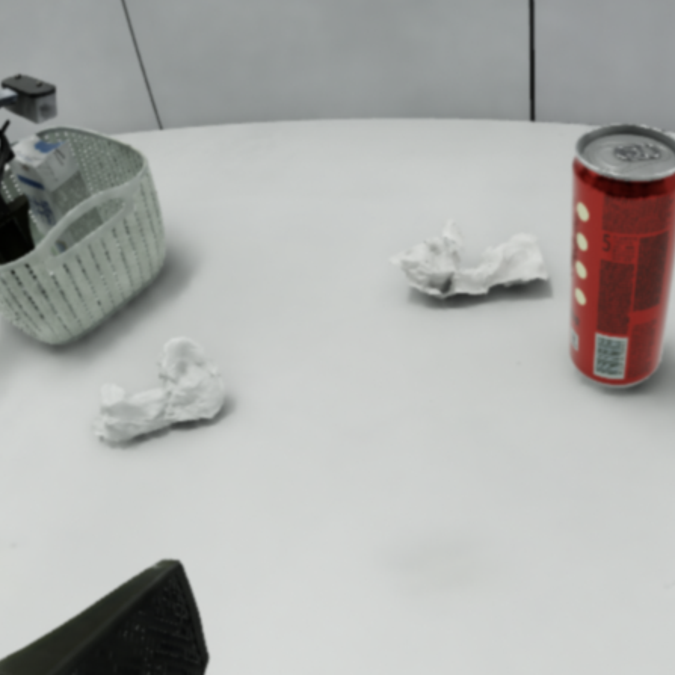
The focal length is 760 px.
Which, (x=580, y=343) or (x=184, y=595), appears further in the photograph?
(x=580, y=343)

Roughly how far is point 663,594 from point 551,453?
103mm

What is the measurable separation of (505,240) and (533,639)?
0.310m

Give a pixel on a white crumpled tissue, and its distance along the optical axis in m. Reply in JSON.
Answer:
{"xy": [512, 263], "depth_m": 0.492}

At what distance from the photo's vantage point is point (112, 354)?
549 millimetres

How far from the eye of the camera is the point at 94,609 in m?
0.102

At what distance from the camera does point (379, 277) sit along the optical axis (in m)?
0.543

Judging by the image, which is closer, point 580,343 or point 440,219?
point 580,343

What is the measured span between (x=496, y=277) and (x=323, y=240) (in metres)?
0.157

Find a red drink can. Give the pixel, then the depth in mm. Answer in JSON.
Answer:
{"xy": [641, 239], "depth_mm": 344}

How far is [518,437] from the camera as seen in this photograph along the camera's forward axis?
41.3 centimetres

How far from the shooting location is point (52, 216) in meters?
0.611

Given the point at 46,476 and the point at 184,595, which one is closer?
the point at 184,595

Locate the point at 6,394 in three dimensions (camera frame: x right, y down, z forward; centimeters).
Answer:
(-25.5, 3.5, 54.8)

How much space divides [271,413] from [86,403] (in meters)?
0.144

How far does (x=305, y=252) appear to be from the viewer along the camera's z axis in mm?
584

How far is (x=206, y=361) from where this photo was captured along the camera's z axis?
46.9cm

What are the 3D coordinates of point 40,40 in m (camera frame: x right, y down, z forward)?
(-0.346, -0.340, 0.782)

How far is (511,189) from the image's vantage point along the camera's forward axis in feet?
1.954
